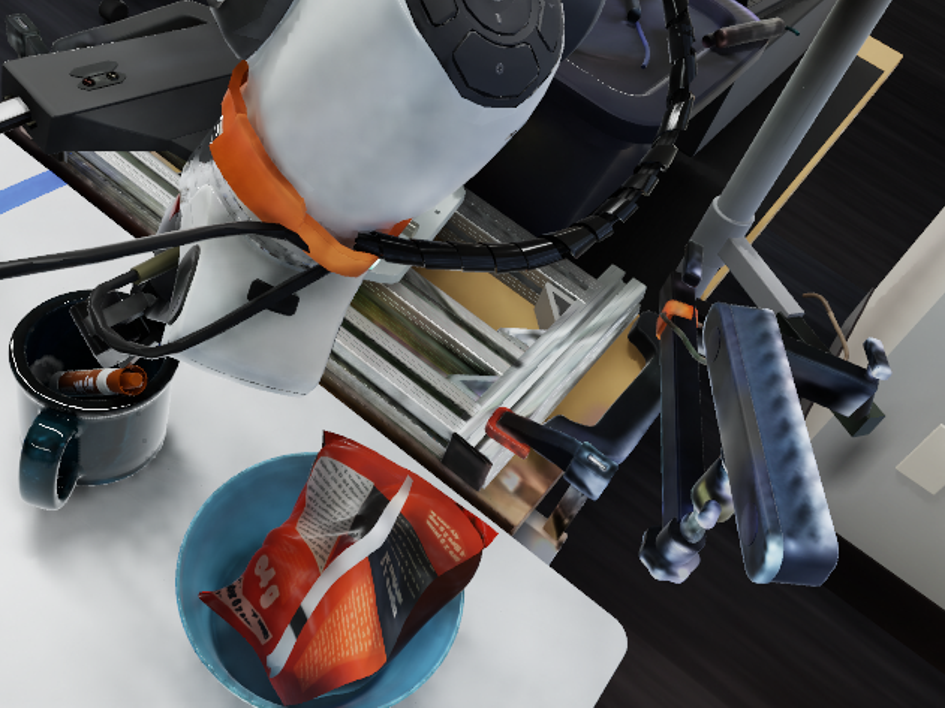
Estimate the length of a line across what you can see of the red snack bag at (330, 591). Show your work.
True size ≈ 14.5 cm
Opposite edges: (268, 674), (419, 476)
Size in the image = √((419 - 268)² + (674 - 476)²) = 249 px
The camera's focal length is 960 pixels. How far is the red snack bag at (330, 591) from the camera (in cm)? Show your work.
Depth = focal length · true size / size in the image = 960 · 14.5 / 249 = 55.9 cm
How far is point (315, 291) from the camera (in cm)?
40.3
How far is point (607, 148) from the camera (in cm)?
82.9
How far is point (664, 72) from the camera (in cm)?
87.0
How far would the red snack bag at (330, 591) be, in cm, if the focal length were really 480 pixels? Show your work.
Depth = focal length · true size / size in the image = 480 · 14.5 / 249 = 28.0 cm
